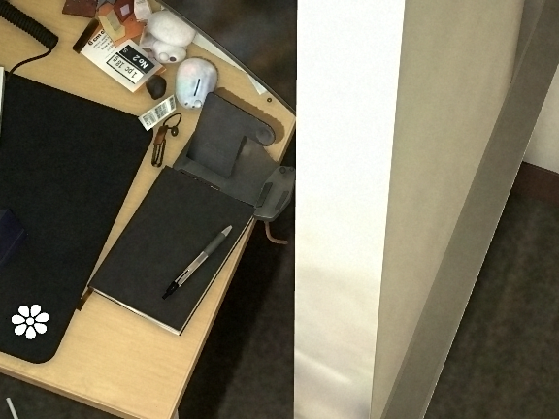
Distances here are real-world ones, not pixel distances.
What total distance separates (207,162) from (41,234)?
25.4cm

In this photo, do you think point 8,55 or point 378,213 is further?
point 8,55

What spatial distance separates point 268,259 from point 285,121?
2.492 feet

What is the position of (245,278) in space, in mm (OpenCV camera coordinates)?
(-58, 118, 4537)

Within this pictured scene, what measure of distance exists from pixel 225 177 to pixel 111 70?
0.795 ft

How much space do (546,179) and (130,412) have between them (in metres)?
1.14

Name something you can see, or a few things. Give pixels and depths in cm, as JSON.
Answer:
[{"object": "dark hardcover notebook", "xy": [167, 246], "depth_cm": 372.4}, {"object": "flat product package", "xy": [133, 69], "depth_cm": 384.4}, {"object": "dark grey gadget", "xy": [233, 148], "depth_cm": 373.6}]

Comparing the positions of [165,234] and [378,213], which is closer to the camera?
[378,213]

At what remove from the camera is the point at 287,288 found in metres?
4.53

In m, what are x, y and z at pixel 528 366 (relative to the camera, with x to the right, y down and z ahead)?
(0.415, 0.261, 4.471)

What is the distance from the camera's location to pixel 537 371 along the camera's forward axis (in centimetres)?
446.7

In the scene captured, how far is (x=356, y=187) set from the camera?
124.70 inches

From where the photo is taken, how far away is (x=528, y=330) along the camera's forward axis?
4498 mm

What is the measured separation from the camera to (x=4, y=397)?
444.8 cm

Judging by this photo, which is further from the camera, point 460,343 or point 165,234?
point 460,343

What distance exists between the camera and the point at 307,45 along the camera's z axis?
2892 millimetres

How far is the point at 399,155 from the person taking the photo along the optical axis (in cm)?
313.3

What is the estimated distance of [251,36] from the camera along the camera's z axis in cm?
364.1
